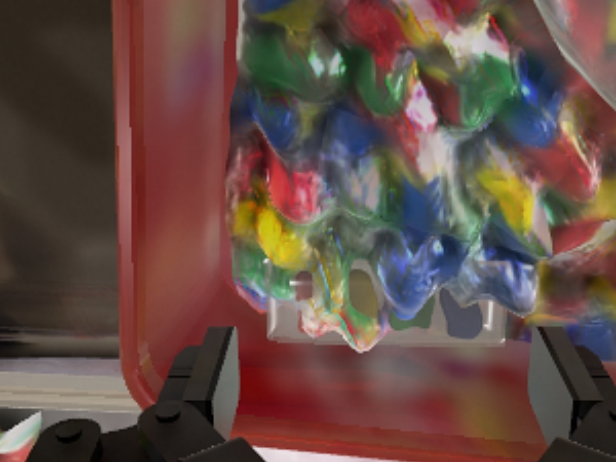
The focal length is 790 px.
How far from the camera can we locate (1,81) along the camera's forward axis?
0.253 meters

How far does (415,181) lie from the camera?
0.213 meters

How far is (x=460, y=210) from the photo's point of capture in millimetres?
226

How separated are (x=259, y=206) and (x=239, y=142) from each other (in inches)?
0.88

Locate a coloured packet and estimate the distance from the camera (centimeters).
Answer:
[450,181], 22.7 centimeters

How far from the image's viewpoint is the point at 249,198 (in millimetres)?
245

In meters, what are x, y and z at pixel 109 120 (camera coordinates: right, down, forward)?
(-0.063, -0.036, 0.255)

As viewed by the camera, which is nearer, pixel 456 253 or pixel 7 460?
pixel 456 253

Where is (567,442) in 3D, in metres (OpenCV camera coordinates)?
(0.048, 0.039, 0.143)

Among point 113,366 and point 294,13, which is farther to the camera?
point 113,366

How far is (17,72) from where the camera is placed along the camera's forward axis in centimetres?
25.2

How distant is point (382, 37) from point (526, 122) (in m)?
0.045

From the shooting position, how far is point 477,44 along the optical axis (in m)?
0.212

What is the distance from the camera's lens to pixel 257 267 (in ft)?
0.825

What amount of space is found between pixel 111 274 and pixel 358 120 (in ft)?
0.356

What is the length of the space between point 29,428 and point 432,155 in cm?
16.9

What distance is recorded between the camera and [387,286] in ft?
0.760
